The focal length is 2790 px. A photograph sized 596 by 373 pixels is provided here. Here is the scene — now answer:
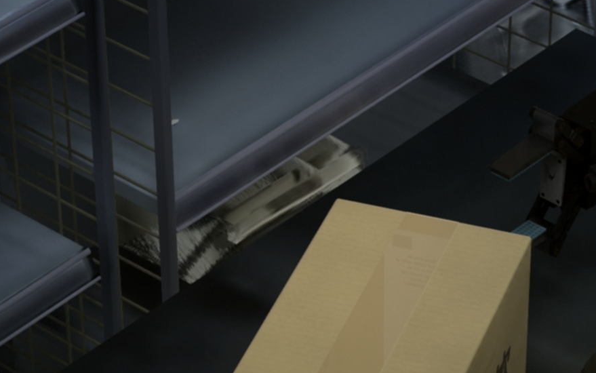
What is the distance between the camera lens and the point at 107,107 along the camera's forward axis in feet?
8.655

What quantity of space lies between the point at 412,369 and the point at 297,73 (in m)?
0.756

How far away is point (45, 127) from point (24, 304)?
0.281 meters

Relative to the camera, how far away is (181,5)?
3.102m

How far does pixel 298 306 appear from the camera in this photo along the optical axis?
92.85 inches

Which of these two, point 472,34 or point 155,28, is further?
point 472,34

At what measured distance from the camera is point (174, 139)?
9.474 ft

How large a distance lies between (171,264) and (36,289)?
15.9 centimetres

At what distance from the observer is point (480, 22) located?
3.098 metres

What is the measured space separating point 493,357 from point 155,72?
48.8 centimetres

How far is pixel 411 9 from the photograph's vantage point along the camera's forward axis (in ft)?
10.134

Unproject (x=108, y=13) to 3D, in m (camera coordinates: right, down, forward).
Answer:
(-0.205, -0.187, 3.025)

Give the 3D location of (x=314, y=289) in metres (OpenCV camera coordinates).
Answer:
(0.014, 0.088, 2.377)

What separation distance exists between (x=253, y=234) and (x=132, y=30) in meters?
0.262

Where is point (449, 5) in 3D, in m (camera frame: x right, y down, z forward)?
(0.168, -0.201, 3.095)

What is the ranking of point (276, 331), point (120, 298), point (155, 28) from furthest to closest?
point (120, 298) → point (155, 28) → point (276, 331)

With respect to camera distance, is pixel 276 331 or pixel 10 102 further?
pixel 10 102

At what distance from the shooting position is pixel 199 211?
2822mm

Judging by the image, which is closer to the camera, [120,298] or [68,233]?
[120,298]

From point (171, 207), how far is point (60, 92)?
27.0cm

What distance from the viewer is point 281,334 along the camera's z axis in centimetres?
232.7

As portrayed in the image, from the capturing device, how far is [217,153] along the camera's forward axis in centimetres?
286.6

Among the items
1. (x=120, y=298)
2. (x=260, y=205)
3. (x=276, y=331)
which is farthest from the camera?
(x=260, y=205)
